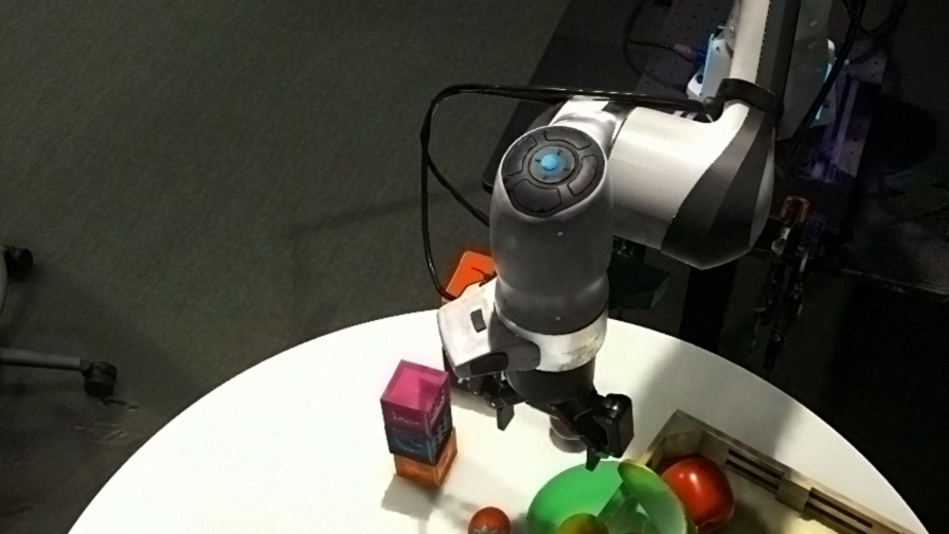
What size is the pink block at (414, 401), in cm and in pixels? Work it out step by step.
True size ≈ 7.4 cm
Opposite edges: (405, 433), (425, 365)
Apparent size = √((425 - 405)² + (433 - 365)²) = 71 px
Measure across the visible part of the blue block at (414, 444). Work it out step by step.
True size ≈ 7.0 cm
Opposite edges: (392, 453), (452, 431)
Apparent size = √((452 - 392)² + (453 - 431)²) = 64 px
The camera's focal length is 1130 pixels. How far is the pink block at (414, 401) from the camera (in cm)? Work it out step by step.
Depth = focal length · true size / apparent size = 1130 · 7.4 / 71 = 117.8 cm
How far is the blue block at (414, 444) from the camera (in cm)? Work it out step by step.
Depth = focal length · true size / apparent size = 1130 · 7.0 / 64 = 123.6 cm
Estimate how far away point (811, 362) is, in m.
2.20
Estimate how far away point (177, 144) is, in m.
2.68
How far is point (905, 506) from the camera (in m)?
1.21
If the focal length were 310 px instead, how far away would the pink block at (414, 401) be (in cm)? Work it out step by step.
Depth = focal length · true size / apparent size = 310 · 7.4 / 71 = 32.3 cm
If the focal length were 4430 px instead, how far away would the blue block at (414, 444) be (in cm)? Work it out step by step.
Depth = focal length · true size / apparent size = 4430 · 7.0 / 64 = 484.5 cm
